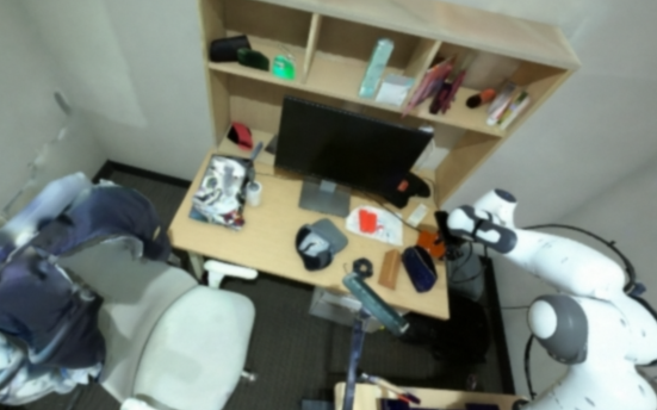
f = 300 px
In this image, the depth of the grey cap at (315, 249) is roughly 131 cm.
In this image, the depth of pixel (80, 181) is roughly 73 cm.
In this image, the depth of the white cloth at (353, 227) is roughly 143 cm.
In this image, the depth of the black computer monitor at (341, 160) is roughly 124 cm.
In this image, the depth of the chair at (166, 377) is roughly 112 cm.
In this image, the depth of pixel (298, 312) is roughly 189 cm.
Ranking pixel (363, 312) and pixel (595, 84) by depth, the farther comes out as pixel (595, 84).
